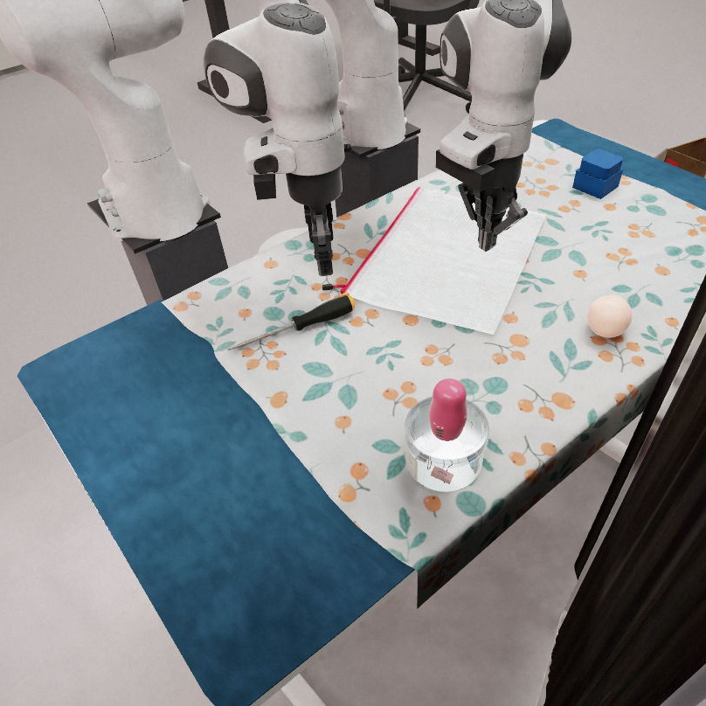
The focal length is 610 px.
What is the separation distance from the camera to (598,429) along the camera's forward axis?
79.7 cm

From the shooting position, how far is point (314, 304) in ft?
3.166

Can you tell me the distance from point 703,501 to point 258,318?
2.194 feet

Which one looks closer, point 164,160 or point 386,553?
point 386,553

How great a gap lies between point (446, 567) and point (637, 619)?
21.4 cm

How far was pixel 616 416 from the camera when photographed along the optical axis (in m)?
0.816

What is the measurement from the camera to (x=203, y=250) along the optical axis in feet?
3.816

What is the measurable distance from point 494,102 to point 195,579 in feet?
2.235

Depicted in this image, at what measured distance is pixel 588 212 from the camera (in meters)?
1.103

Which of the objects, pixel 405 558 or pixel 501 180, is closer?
pixel 405 558

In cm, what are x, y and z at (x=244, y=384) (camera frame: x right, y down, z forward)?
(-14.9, 4.4, 85.0)

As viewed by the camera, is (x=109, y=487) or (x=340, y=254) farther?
(x=340, y=254)

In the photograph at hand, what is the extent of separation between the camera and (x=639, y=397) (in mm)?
840

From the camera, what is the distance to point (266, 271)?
103.2 centimetres

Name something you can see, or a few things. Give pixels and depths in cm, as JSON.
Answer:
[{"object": "peach ball", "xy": [617, 313], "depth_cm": 83.2}, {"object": "blue block", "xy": [595, 170], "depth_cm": 111.2}, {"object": "clear plastic jar", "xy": [446, 484], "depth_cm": 69.1}, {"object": "pink nesting doll", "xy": [453, 405], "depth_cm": 62.8}, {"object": "white pouch", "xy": [450, 289], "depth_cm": 96.6}, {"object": "black screwdriver", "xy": [331, 310], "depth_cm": 91.5}]

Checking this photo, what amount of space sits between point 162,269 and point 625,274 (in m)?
0.799

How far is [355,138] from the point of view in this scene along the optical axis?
1.306 meters

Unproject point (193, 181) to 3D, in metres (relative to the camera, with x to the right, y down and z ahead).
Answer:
(-0.285, -0.308, 1.136)
